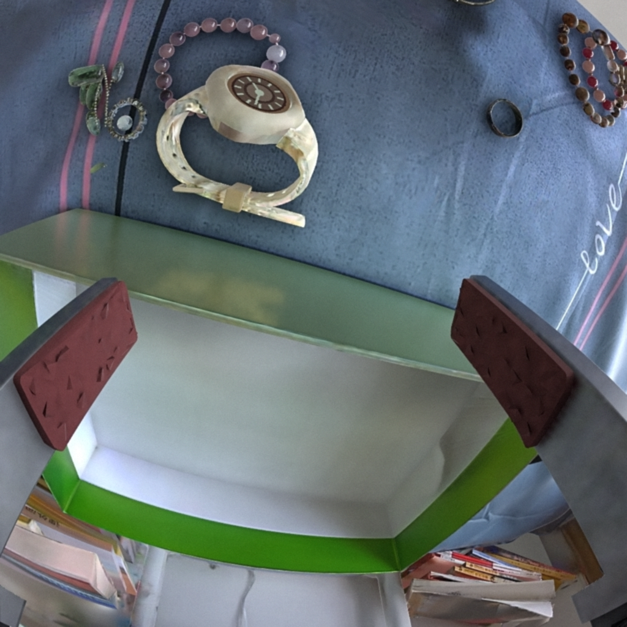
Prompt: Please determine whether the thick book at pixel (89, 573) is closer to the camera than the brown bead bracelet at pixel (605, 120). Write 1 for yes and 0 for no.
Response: 0

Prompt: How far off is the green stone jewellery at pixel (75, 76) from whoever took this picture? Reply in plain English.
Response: From where the picture was taken, the green stone jewellery at pixel (75, 76) is about 0.093 m away.

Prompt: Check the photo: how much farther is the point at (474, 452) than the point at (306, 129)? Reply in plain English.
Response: The distance from the camera to the point at (474, 452) minus the distance to the point at (306, 129) comes out to 0.071 m.

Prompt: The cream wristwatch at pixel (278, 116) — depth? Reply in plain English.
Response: The distance between the lens and the cream wristwatch at pixel (278, 116) is 0.099 m.

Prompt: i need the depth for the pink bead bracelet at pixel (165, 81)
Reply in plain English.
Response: From the viewpoint of this photo, the pink bead bracelet at pixel (165, 81) is 0.109 m away.

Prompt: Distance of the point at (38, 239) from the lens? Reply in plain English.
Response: The point at (38, 239) lies at roughly 0.092 m from the camera.

